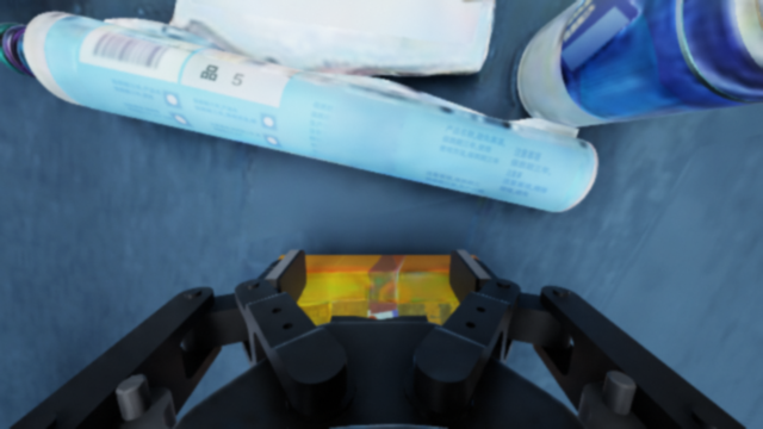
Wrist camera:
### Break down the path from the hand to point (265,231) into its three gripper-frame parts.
Left 0.084 meters; up 0.004 meters; forward 0.049 meters

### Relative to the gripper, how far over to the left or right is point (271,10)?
Left 0.054 meters

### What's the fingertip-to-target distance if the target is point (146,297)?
0.196 meters

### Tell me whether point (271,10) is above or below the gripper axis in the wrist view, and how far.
Up 0.133 meters

